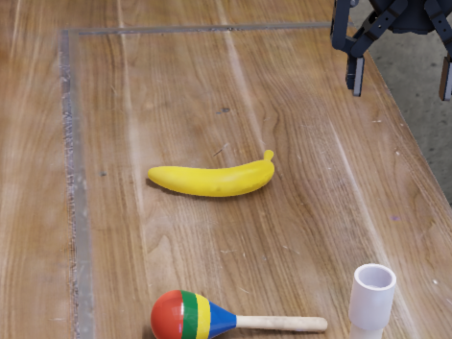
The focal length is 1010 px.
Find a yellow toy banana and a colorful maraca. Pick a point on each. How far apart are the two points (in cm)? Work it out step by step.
Yellow toy banana: at (255, 174), depth ~ 128.0 cm
Colorful maraca: at (204, 322), depth ~ 103.5 cm
Gap in the image plane ~ 17.4 cm
Depth gap = 128.0 - 103.5 = 24.5 cm
Distance = sqrt(gap in the image plane**2 + depth gap**2) = sqrt(17.4**2 + 24.5**2) = 30.1 cm
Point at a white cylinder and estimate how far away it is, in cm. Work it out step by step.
Position in the image: (367, 307)
Edge pixels: (366, 330), (377, 264)
Size in the image = sqrt((377 - 366)**2 + (330 - 264)**2) = 67 px
Physical size ~ 5.5 cm
Depth = focal length * physical size / size in the image = 1010 * 5.5 / 67 = 82.9 cm
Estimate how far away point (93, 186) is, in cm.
130.0
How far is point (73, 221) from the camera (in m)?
1.239
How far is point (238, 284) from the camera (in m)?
1.151
